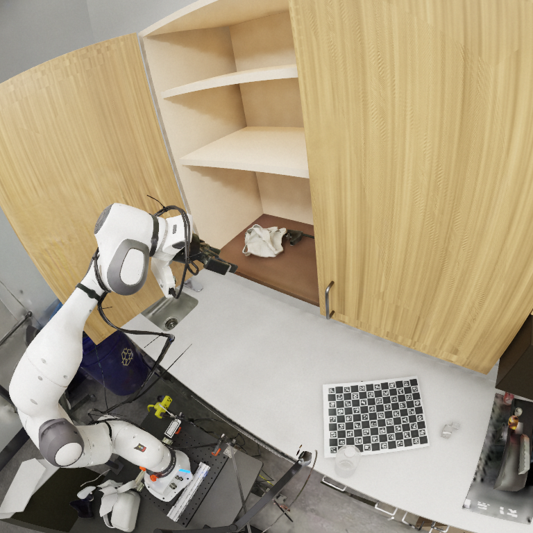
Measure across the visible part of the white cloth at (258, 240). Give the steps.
Physical size: about 11.8 cm
Edge pixels: (245, 239), (281, 243)
Size in pixels = sqrt((281 - 245)^2 + (243 - 239)^2) = 36 px
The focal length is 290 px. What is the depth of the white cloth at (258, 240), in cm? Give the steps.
Depth = focal length * physical size / size in pixels = 290 * 11.8 / 36 = 95.1 cm
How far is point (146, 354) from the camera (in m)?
1.914
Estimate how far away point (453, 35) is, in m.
0.240
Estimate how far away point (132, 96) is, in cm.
57.3
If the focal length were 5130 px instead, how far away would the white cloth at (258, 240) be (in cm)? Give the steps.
Depth = focal length * physical size / size in pixels = 5130 * 11.8 / 36 = 1681.5 cm
